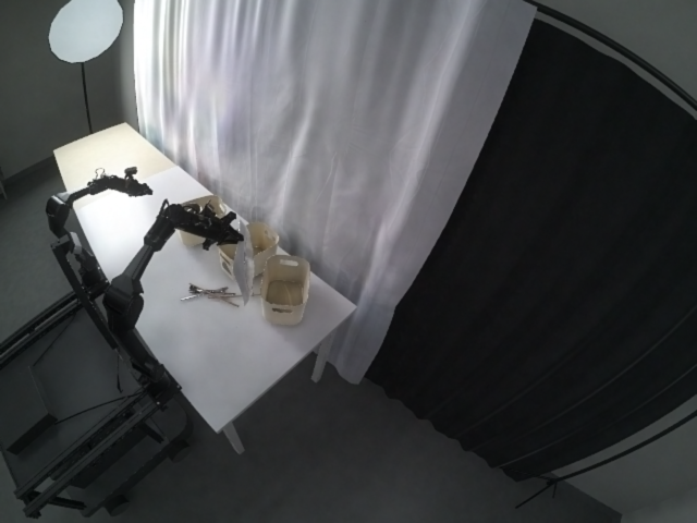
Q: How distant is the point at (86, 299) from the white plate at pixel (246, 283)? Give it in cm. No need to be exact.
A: 54 centimetres.
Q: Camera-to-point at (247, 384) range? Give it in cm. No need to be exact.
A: 97 centimetres.
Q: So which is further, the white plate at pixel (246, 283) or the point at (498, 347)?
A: The point at (498, 347).
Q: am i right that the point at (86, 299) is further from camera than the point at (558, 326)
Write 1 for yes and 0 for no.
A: 0
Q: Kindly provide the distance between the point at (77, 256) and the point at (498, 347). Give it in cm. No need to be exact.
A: 170 centimetres.
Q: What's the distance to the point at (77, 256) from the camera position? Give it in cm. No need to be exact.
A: 91 centimetres.
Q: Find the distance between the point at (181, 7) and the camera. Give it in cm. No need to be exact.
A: 118 centimetres.
